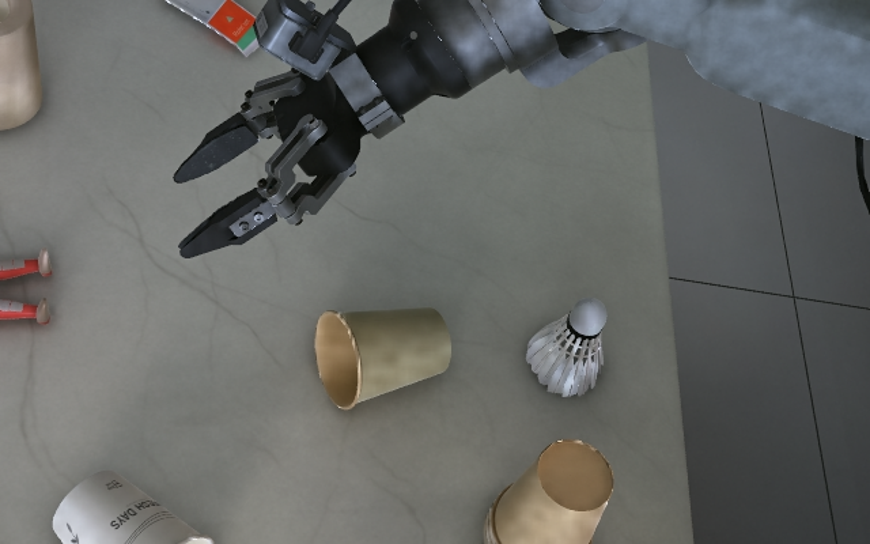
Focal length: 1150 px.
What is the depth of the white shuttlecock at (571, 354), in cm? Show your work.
Real size ~ 6.5 cm
Edge pixels: (538, 380), (602, 331)
Size in pixels = sqrt((602 - 538)**2 + (380 - 331)**2) = 81 px
Depth = focal length * real size / size in pixels = 1150 * 6.5 / 81 = 92.3 cm
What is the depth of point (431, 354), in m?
0.846
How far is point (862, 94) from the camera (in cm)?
64.7
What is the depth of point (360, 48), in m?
0.673
